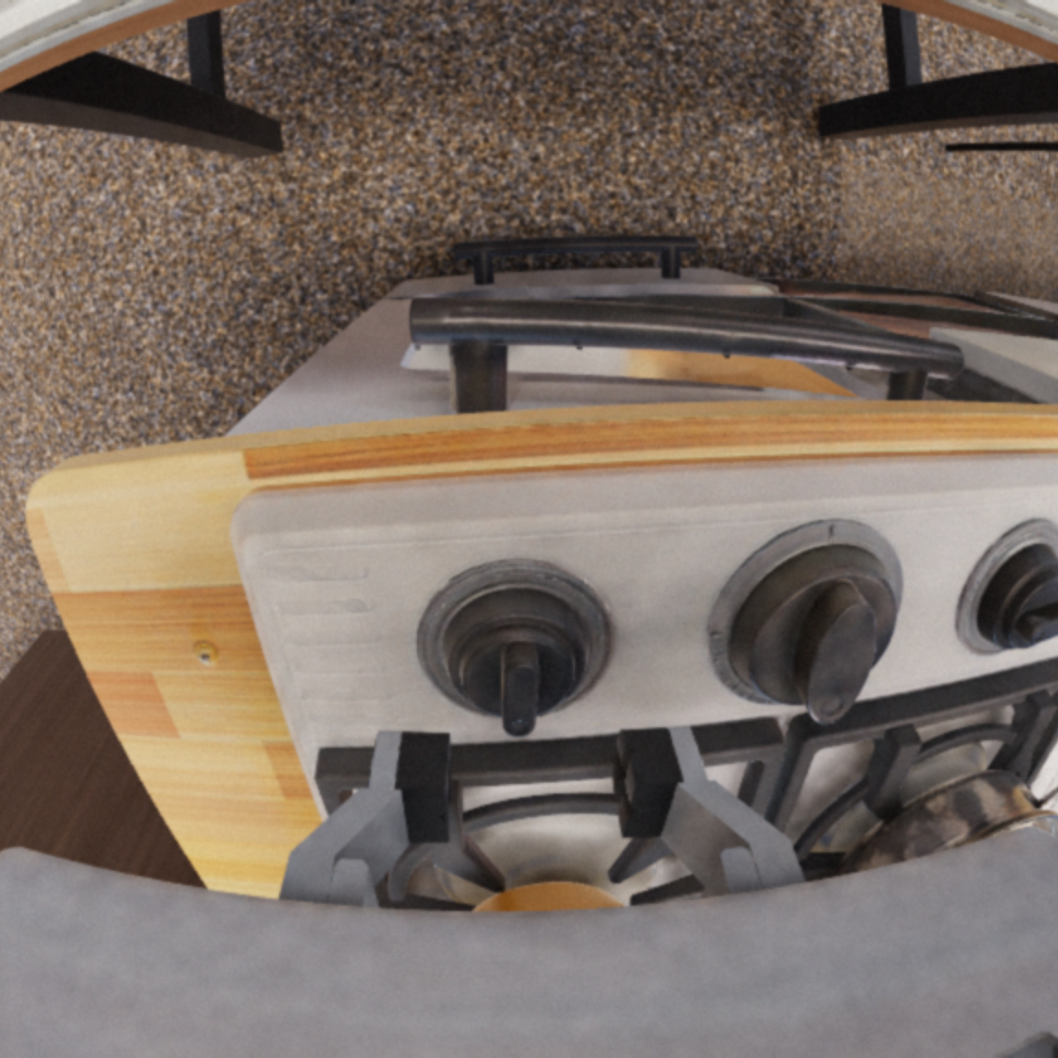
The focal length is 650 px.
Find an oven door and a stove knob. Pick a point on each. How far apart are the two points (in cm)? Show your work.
Oven door: pixel (509, 287), depth ≈ 46.8 cm
Stove knob: pixel (542, 640), depth ≈ 14.2 cm
Difference across the image ≈ 20.7 cm
Depth difference = 46.8 - 14.2 = 32.6 cm
Straight-line distance = sqrt(difference across the image^2 + depth difference^2) = sqrt(20.7^2 + 32.6^2) = 38.6 cm
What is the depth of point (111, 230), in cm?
58.3
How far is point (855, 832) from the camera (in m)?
0.198
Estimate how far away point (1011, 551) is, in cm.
14.8
